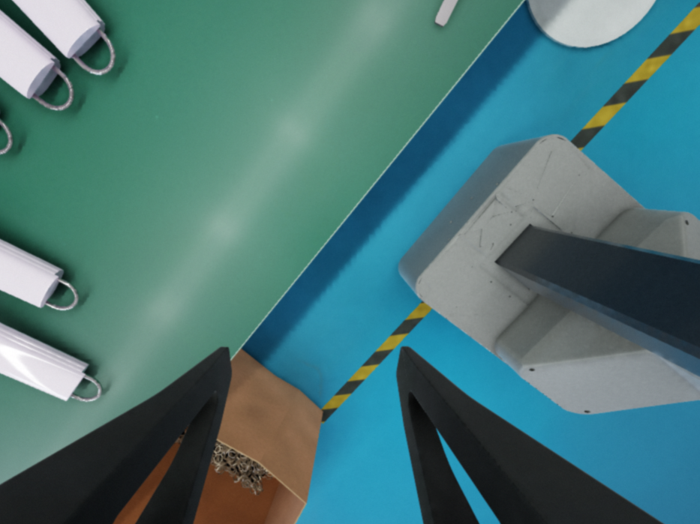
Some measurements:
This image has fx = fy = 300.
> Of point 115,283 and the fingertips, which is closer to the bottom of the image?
the fingertips
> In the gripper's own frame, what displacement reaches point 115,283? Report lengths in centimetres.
left by 19.6cm, then down by 6.6cm, then forward by 15.8cm
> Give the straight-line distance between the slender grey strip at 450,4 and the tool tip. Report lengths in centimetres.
27.4cm
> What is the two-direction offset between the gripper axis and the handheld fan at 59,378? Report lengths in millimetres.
left by 244mm, then down by 145mm
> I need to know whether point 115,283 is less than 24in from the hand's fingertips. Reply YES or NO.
YES
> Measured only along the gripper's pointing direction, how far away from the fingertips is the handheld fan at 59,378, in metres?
0.117m
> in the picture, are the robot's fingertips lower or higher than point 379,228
lower
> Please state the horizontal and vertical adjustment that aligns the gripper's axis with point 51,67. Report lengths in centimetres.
left by 20.9cm, then up by 11.5cm
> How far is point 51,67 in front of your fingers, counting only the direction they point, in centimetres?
18.0cm
